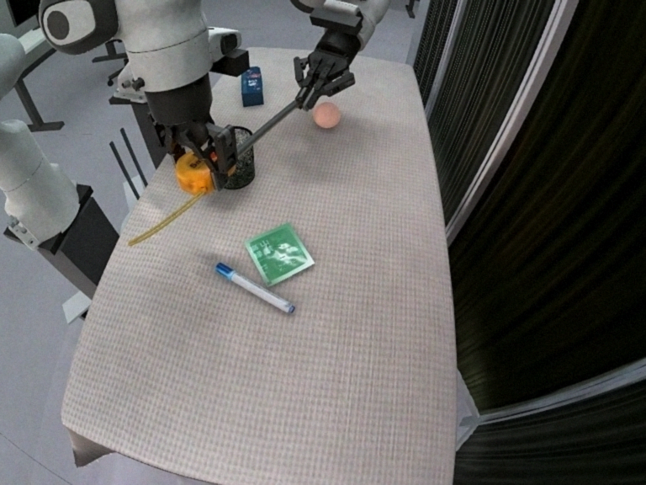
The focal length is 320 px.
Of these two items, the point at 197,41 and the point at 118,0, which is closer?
the point at 118,0

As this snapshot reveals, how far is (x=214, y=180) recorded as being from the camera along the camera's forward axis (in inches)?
15.66

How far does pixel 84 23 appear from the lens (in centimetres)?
18.4

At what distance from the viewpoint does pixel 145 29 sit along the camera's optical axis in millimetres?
213

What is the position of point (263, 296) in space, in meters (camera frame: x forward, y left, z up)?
(0.469, 0.088, -0.080)

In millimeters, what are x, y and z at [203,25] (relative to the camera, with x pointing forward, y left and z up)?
(249, 115, 209)

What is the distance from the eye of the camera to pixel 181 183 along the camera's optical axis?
0.397 meters

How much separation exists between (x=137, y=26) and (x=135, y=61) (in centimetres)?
3.8

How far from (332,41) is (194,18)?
13.40 inches

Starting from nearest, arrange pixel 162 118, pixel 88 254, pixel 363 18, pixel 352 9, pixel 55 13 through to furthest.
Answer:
pixel 55 13 < pixel 162 118 < pixel 352 9 < pixel 363 18 < pixel 88 254

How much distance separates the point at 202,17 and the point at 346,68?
0.340m

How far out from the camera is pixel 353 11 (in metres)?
0.454

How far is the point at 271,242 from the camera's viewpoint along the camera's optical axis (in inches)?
20.90

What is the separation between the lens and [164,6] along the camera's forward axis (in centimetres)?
20.0

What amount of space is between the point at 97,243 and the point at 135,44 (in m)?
0.553

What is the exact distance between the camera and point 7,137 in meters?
0.325
